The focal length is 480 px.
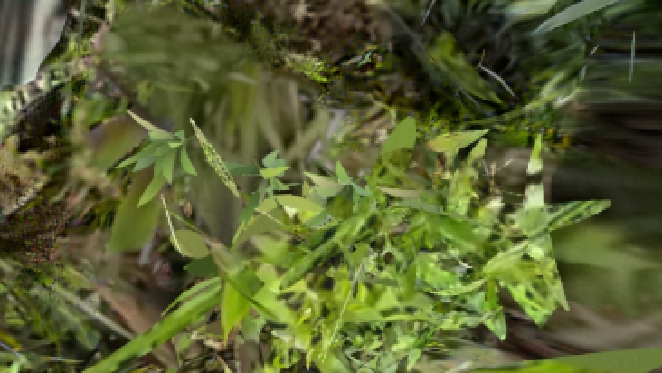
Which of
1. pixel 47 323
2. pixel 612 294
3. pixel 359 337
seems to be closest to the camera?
pixel 612 294

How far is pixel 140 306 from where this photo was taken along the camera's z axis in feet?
0.812

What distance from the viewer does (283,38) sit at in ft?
0.727

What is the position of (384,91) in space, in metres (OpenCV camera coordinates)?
(0.026, -0.045, 0.221)

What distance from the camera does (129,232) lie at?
251 millimetres

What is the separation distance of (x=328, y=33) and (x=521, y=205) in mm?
114

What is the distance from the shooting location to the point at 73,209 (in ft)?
0.815

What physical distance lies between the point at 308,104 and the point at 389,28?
0.171ft

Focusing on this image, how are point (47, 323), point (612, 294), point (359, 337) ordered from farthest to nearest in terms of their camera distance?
point (47, 323) > point (359, 337) > point (612, 294)

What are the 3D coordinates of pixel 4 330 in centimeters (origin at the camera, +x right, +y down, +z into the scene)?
(-13.8, 6.1, 23.8)

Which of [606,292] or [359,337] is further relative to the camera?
[359,337]

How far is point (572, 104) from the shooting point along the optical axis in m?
0.200

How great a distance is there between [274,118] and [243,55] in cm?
3.2

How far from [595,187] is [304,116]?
13.3cm

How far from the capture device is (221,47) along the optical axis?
226 mm

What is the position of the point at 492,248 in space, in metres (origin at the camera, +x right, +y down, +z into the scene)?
(0.067, 0.025, 0.194)

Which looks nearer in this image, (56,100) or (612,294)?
(612,294)

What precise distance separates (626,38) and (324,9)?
12.8 centimetres

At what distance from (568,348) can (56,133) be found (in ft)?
0.803

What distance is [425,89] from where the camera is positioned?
21.8 centimetres

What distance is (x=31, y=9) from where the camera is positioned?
0.191 metres

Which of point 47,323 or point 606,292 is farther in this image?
point 47,323

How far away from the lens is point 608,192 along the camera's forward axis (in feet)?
0.605
